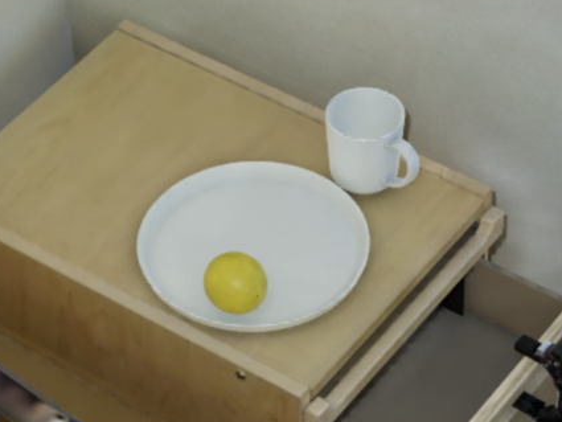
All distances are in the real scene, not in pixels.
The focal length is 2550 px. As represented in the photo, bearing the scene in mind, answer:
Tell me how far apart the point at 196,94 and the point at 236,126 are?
7.6 cm

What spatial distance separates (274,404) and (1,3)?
78.4 centimetres

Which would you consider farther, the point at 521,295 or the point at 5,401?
the point at 521,295

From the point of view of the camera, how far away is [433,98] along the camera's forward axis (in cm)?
310.3

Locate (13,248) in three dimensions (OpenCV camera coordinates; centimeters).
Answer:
(-30.6, 4.2, 291.2)

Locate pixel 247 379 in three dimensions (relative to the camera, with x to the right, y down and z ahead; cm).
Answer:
(-3.6, 18.4, 278.6)

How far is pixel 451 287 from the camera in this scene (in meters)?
2.932

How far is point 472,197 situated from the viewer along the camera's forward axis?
2968 millimetres

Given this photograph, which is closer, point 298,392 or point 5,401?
point 5,401

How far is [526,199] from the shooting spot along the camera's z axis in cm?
311.0

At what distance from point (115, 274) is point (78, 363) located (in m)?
0.150

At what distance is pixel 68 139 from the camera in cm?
304.7

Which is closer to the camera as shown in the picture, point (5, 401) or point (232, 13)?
point (5, 401)

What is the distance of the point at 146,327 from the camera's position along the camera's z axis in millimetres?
2846

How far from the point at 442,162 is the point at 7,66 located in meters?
0.611

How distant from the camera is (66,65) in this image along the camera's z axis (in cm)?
348.8

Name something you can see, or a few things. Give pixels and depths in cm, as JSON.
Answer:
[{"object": "white mug", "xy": [376, 148], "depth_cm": 290.4}, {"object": "yellow lemon", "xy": [224, 285], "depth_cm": 278.8}]

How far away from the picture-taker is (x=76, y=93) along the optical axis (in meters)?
3.106
